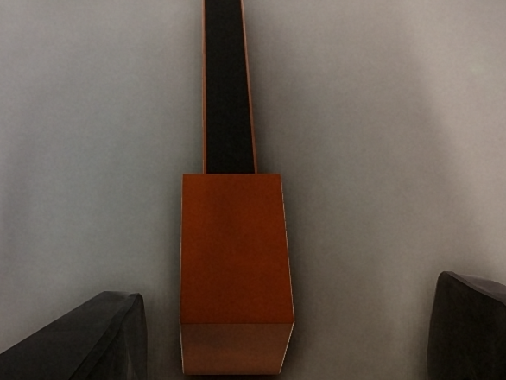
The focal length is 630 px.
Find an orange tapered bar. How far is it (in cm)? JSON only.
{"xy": [230, 205], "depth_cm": 8.6}
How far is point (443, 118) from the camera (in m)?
0.121
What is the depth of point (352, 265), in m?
0.102
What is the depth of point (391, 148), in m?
0.116
